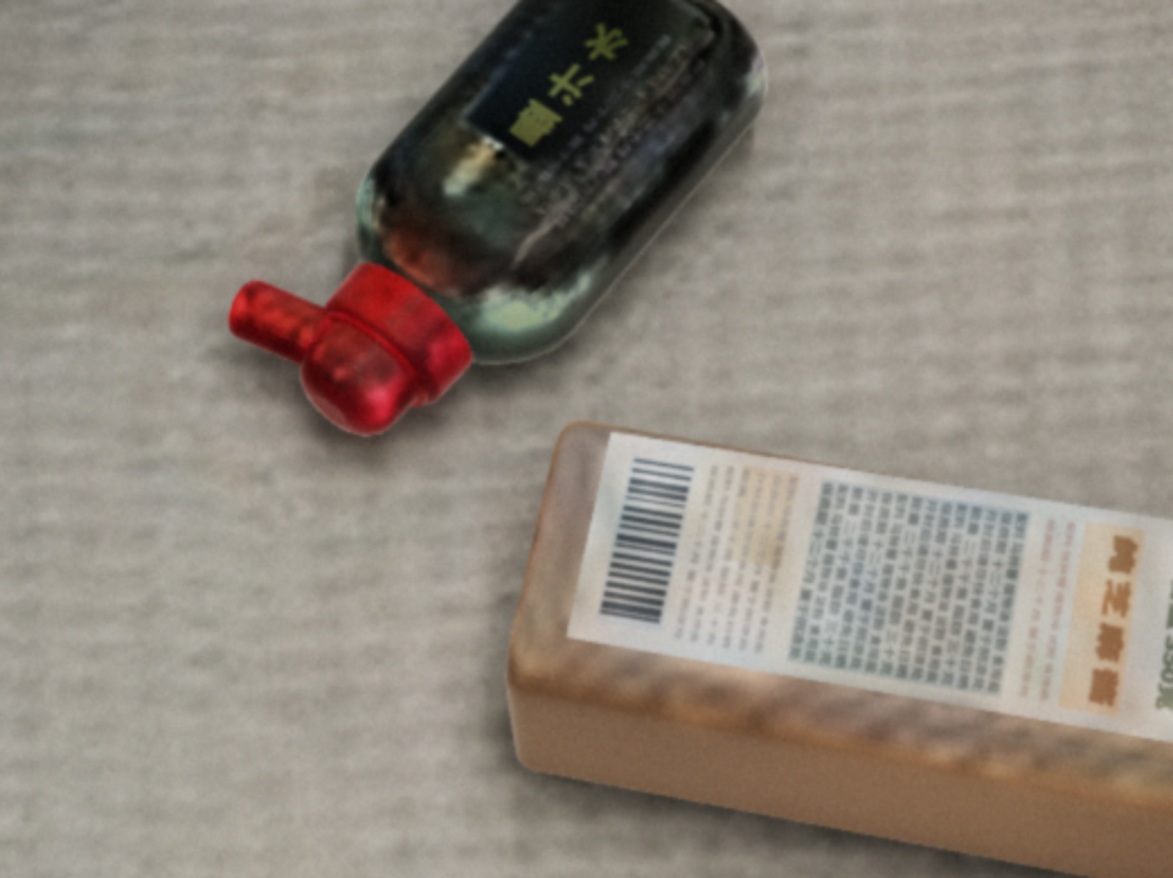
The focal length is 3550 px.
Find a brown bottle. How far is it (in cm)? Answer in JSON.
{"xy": [766, 590], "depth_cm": 61.5}
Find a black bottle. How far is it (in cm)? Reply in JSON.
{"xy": [516, 145], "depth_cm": 67.6}
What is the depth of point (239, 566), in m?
0.682
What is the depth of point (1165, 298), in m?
0.691
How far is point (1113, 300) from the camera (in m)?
0.692
